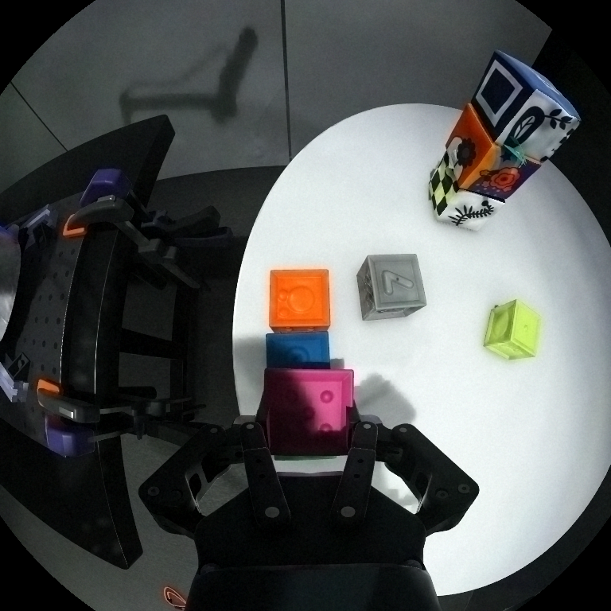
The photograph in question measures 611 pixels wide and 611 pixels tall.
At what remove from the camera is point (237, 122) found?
0.89 meters

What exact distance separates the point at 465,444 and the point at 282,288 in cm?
28.6

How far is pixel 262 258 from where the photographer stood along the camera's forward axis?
0.29 metres

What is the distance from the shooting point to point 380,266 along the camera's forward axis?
0.24 metres

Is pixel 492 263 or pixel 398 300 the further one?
pixel 492 263

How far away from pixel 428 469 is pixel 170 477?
11.0 cm

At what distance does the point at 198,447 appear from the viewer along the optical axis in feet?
0.33

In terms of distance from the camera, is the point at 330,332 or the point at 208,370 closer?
the point at 330,332

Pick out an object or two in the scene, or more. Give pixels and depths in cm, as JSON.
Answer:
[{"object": "blue patterned cube", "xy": [517, 122], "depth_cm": 12.5}, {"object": "grey cube", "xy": [403, 293], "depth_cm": 23.2}, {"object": "orange purple patterned cube", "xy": [484, 166], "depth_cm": 18.6}, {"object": "yellow green cube", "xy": [515, 325], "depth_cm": 22.3}, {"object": "pink cube", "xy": [311, 432], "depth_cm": 13.9}]

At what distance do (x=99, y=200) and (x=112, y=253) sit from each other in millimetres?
58

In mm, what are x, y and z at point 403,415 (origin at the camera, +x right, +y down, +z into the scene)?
(109, 122, 250)

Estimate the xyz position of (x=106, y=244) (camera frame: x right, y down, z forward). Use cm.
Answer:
(-20.9, -6.4, 20.6)

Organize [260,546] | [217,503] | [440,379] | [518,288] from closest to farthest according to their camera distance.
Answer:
[260,546] → [440,379] → [518,288] → [217,503]

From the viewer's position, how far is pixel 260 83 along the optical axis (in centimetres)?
70.8

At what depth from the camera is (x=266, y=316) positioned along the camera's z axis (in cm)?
27.6

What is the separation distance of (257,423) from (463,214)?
13.13 inches

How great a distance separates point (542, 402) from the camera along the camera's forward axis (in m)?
0.25

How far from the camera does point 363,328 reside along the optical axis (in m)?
0.27
